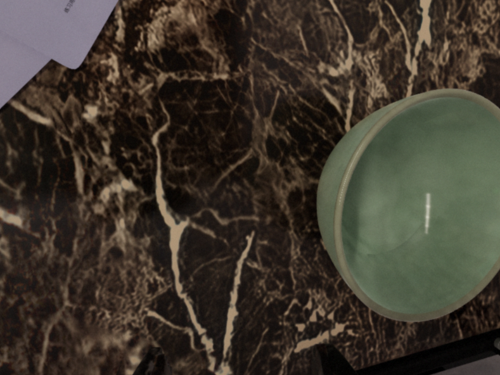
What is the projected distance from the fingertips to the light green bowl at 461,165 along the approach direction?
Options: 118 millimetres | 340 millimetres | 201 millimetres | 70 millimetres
118 millimetres
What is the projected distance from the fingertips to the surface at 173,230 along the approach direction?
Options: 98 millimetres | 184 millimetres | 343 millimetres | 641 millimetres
98 millimetres
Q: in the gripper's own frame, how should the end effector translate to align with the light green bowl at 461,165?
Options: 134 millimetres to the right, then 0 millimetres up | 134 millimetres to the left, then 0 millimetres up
134 millimetres to the right, then 0 millimetres up
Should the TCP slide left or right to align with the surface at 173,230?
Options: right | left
left
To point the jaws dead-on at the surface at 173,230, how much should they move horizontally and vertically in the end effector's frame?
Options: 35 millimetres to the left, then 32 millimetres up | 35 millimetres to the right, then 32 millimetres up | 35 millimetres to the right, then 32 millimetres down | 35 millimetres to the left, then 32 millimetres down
35 millimetres to the left, then 32 millimetres down
